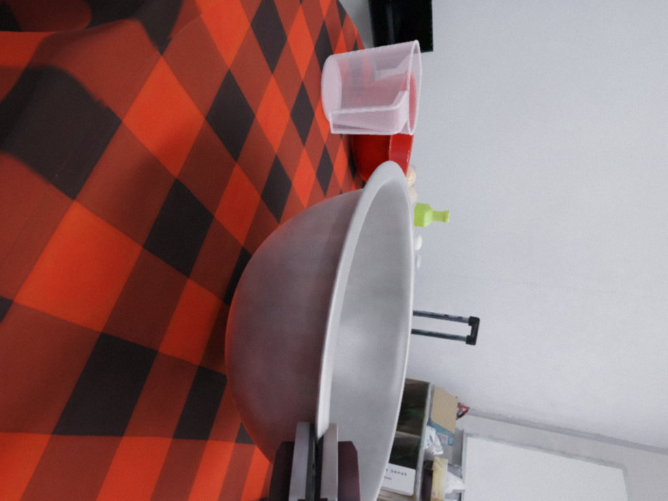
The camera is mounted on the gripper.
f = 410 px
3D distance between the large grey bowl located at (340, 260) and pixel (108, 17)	15cm
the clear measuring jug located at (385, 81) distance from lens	36cm
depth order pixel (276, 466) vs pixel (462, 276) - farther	Pixel (462, 276)
